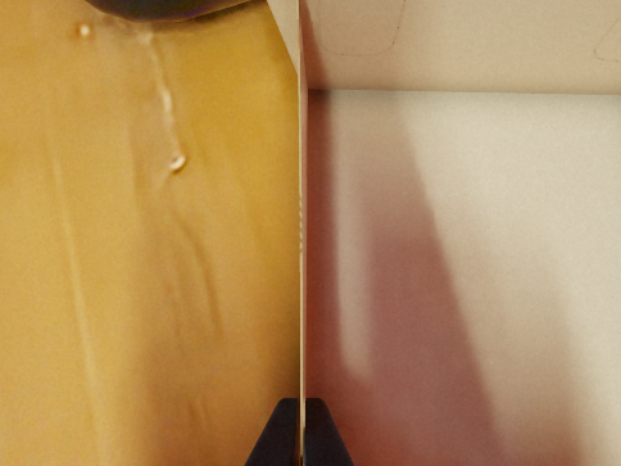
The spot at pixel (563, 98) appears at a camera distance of sixteen centimetres.
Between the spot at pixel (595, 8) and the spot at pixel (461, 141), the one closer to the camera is the spot at pixel (595, 8).
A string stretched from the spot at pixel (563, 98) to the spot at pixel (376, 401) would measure nine centimetres.
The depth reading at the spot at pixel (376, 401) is fourteen centimetres.
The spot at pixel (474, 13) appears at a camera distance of twelve centimetres.
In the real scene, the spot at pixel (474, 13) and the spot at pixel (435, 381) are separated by eight centimetres, point to point.
